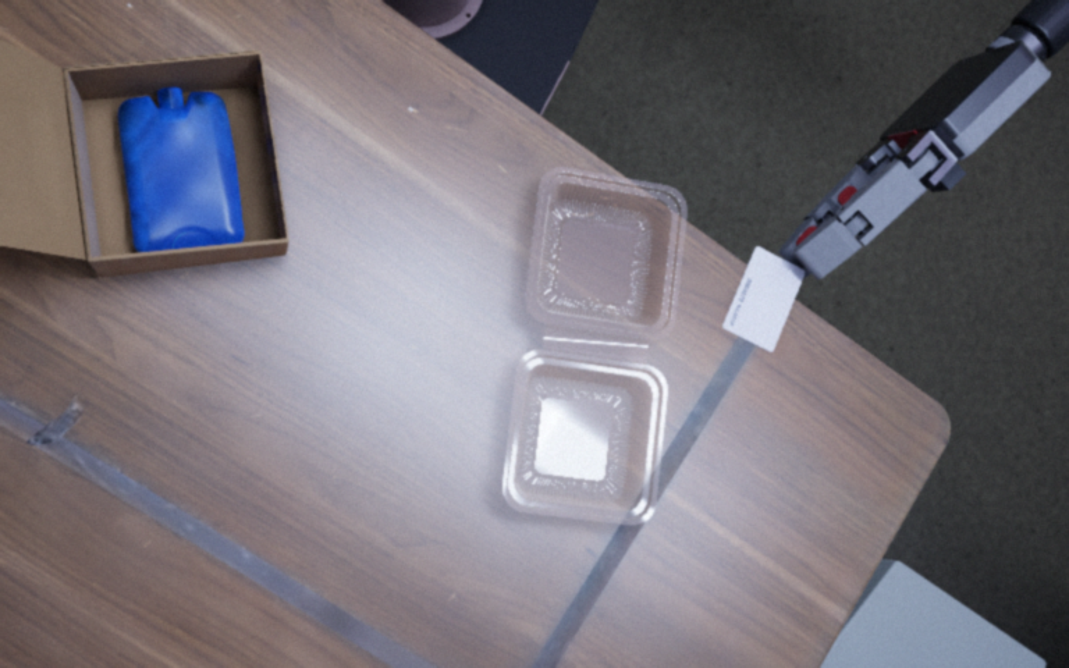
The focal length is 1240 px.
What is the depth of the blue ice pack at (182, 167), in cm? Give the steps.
Actual size ≈ 8.8 cm
Edges: (125, 175), (235, 161)
Size in pixels = √((235 - 125)² + (175 - 161)²) = 111 px
Depth = focal length × actual size / size in pixels = 1240 × 8.8 / 111 = 98.3 cm
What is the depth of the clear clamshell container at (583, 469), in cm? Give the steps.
Actual size ≈ 29.9 cm
Edges: (576, 518), (617, 176)
Size in pixels = √((617 - 576)² + (518 - 176)²) = 344 px
Depth = focal length × actual size / size in pixels = 1240 × 29.9 / 344 = 107.8 cm
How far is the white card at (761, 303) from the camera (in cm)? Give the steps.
Actual size ≈ 8.5 cm
Edges: (746, 340), (781, 259)
Size in pixels = √((781 - 746)² + (340 - 259)²) = 88 px
Depth = focal length × actual size / size in pixels = 1240 × 8.5 / 88 = 119.8 cm
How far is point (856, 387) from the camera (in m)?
1.161
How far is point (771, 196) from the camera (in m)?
2.112
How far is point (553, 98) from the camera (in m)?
2.046
